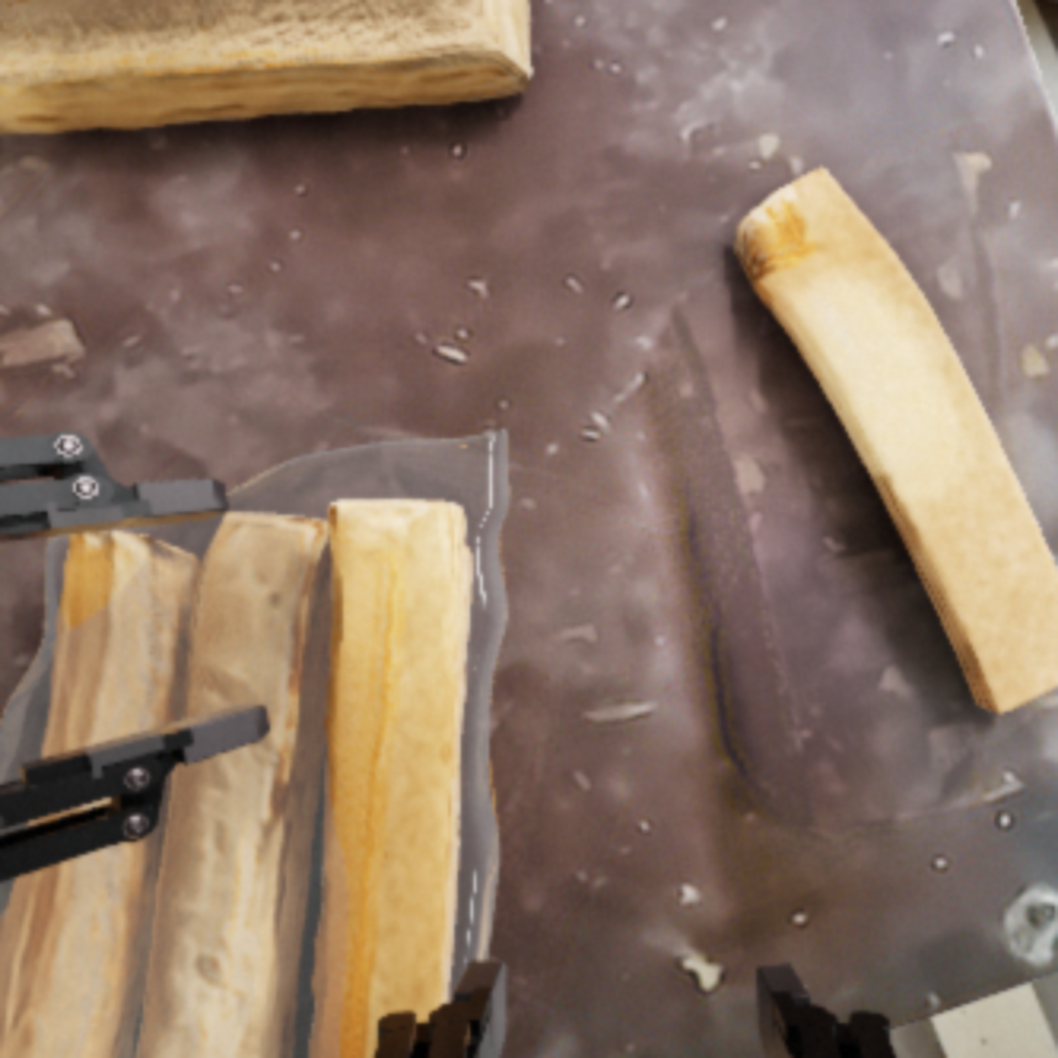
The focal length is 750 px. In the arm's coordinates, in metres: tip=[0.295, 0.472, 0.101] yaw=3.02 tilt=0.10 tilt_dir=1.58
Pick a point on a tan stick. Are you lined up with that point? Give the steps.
Tan stick: at (169, 23)
Going straight down, the gripper lands at: (624, 871)
Gap right in the picture ~ -0.142 m
Gap up in the picture ~ 0.273 m
Picture right, in the arm's axes = (cos(yaw), sin(yaw)) = (cos(3.02), sin(3.02)) = (-0.993, 0.121)
Picture up, in the arm's axes = (-sin(yaw), cos(yaw)) = (-0.121, -0.993)
Move = gap right * picture right + gap up * picture up = -0.142 * (-0.993, 0.121) + 0.273 * (-0.121, -0.993) = (0.108, -0.288) m
Goal = tip + move = (0.295, 0.472) + (0.108, -0.288) = (0.403, 0.184) m
Distance to move = sqrt(0.108**2 + (-0.288)**2) = 0.308 m
Lined up (within 0.02 m)? 0.308 >= 0.02, so no
